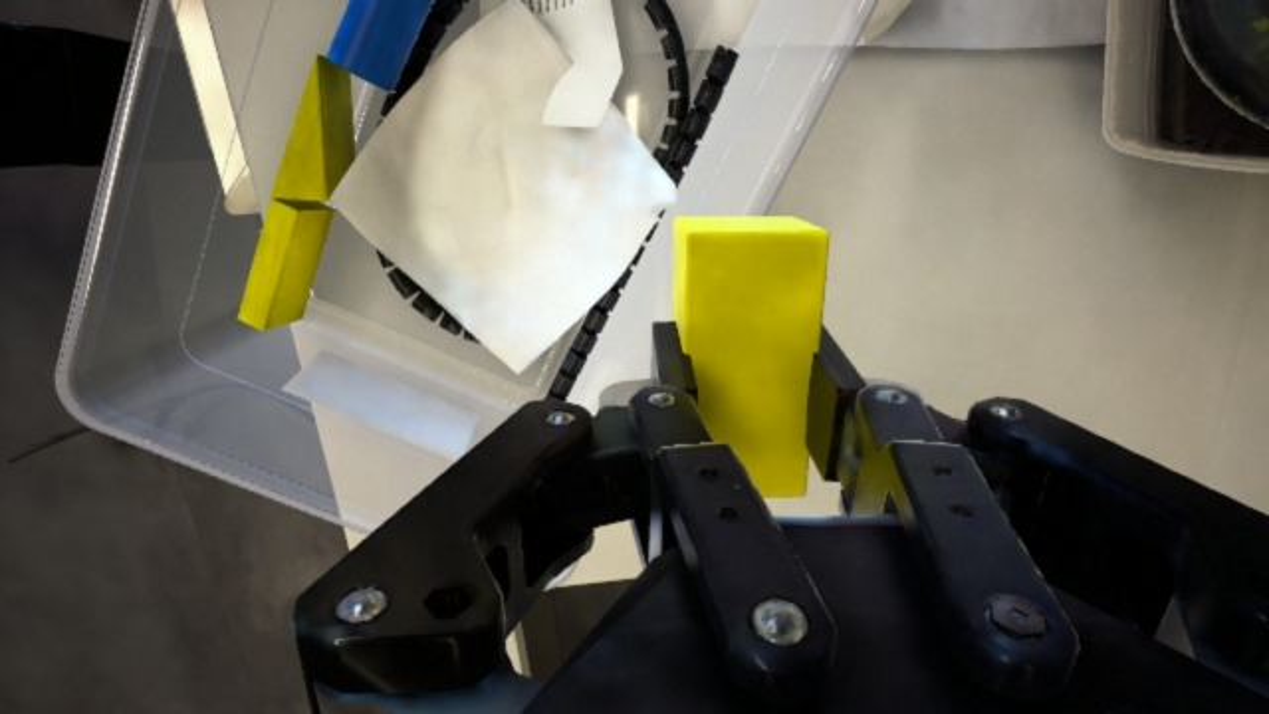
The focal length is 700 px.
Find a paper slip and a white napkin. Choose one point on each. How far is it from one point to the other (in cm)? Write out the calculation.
Paper slip: at (589, 80), depth ≈ 32.2 cm
White napkin: at (542, 227), depth ≈ 33.8 cm
Difference in the image plane ≈ 6.9 cm
Depth difference = 33.8 − 32.2 = 1.6 cm
Straight-line distance = √(difference in the image plane² + depth difference²) = √(6.9² + 1.6²) = 7.1 cm
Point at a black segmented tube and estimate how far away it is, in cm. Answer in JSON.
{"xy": [681, 112], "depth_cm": 32.0}
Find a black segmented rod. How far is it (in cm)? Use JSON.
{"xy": [716, 80], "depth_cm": 31.7}
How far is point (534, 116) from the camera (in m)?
0.33
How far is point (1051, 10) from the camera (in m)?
0.32
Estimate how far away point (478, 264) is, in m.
0.34
